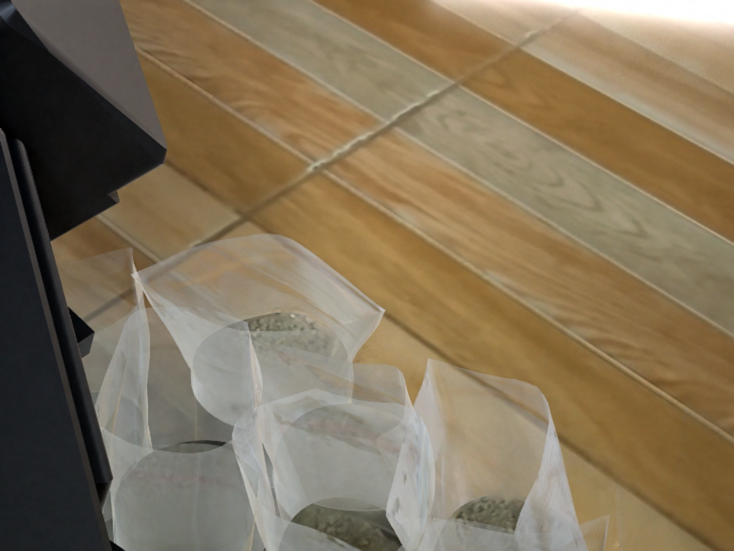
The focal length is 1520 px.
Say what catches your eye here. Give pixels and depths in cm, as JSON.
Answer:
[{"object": "filled translucent bag", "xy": [329, 460], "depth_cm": 60.9}]

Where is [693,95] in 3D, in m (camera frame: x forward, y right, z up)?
(1.034, 0.223, 0.123)

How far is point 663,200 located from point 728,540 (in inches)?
10.32

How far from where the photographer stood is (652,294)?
35.13 inches

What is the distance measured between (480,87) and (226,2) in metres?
0.206

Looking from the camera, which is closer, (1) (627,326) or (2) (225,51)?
(1) (627,326)

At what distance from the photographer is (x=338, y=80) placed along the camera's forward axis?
103.9cm

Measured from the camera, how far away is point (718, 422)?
0.821 metres

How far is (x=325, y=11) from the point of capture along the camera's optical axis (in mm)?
1100

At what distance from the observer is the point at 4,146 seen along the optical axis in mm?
367

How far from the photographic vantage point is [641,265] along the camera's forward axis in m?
0.910

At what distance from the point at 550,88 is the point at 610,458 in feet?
1.067

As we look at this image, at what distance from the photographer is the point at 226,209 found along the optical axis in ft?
3.087

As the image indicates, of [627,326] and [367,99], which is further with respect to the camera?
[367,99]

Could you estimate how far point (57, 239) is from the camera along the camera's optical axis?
918 millimetres

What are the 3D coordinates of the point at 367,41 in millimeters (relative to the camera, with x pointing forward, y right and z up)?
(1073, 0, 165)

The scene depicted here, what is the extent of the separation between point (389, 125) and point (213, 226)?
0.149 metres

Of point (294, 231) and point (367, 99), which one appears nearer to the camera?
point (294, 231)
